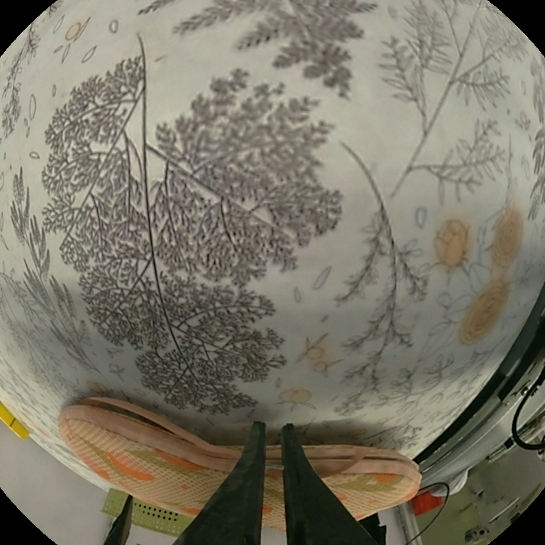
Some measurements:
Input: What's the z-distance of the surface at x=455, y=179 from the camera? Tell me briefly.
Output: About 0.060 meters.
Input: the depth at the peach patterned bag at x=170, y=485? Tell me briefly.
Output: About 0.101 meters from the camera.
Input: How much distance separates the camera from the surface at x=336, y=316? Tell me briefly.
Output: Roughly 0.082 meters.
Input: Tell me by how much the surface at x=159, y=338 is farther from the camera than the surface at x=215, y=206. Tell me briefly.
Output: Just about 0.021 meters.
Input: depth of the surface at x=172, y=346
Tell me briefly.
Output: Roughly 0.087 meters from the viewpoint.
